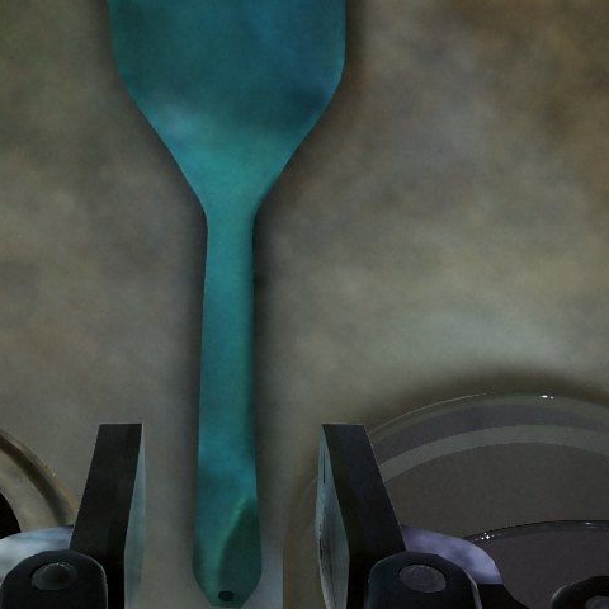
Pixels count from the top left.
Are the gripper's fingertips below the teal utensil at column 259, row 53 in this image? Yes.
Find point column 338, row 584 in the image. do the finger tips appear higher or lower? Higher.
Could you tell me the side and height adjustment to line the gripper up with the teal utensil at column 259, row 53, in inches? Right 0.2 inches, up 2.6 inches.
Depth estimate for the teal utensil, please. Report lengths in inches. 6.0 inches.
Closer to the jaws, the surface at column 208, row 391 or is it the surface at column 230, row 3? The surface at column 208, row 391.
